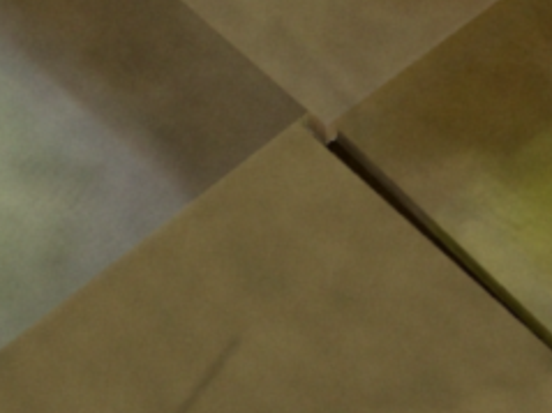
(1) What's the distance from my viewpoint to the point at (426, 287)?
Solution: 7.4 in
(2) From where this photo was taken, how far away is the point at (135, 88)?
Solution: 8.0 in
(3) In three-dimensional space, how far apart are the point at (167, 245) and the point at (426, 287)?
Solution: 1.2 in
